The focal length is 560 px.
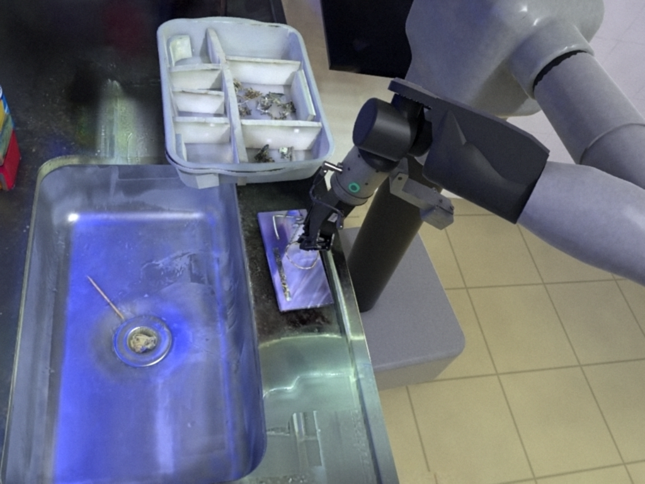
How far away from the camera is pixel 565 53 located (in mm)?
744

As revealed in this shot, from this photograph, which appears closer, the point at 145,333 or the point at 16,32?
the point at 145,333

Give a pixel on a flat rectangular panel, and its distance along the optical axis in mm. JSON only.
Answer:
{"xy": [301, 285], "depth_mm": 833}

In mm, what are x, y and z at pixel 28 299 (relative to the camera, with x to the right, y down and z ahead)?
(-411, 80, 784)

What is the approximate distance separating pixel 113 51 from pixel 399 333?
1.018m

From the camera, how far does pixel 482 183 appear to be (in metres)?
0.587

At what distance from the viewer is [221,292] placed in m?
0.965

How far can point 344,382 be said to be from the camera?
77.0 cm

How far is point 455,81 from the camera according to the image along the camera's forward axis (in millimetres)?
873

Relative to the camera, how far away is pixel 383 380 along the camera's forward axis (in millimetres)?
1599

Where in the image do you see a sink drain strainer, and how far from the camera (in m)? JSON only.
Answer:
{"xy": [138, 339], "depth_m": 0.907}

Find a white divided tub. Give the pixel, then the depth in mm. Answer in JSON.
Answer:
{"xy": [194, 115], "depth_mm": 990}

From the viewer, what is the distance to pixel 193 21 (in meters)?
1.045

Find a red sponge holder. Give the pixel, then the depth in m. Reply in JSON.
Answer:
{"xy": [11, 154], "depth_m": 0.823}

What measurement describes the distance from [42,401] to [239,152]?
18.26 inches

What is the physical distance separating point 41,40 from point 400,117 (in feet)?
2.500

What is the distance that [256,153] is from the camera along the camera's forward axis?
965 mm

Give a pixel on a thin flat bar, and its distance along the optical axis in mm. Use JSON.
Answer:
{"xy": [279, 265], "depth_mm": 843}

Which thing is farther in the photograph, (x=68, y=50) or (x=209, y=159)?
(x=68, y=50)

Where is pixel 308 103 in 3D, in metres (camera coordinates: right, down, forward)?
(-0.025, -0.246, 0.994)

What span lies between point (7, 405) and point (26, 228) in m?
0.259
